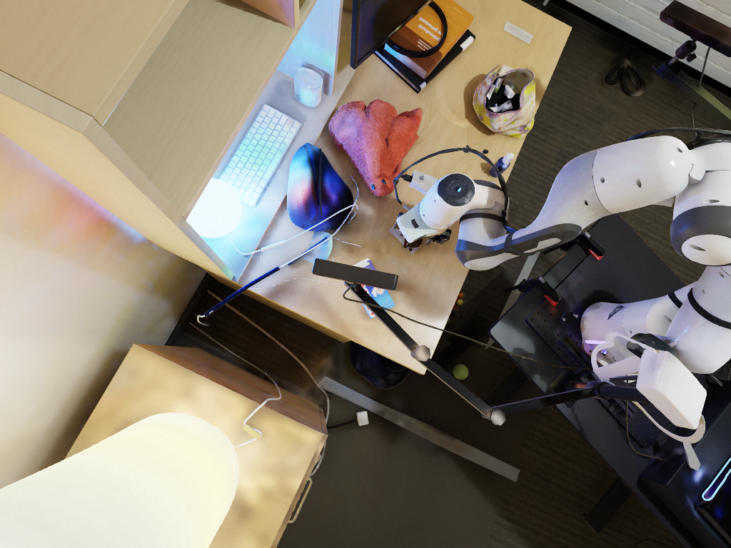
If you measured straight from the blue pouch at (318,178) to the red orange towel at (350,128) with a ruler, what would you get? I need it in inches. -> 6.0 inches
depth from camera for the long thin dark cylinder at (249,285)
I need it in inches. -> 43.3 inches
How far into the scene is the orange book at (455,13), counting from the camera? I need it in inches. -> 50.5 inches
The monitor at (367,24) further away than the white keyboard at (255,162)? Answer yes or no. -> No
Distance between the long thin dark cylinder at (249,285) and the monitor at (367,24) please
I need it in inches. -> 27.1 inches
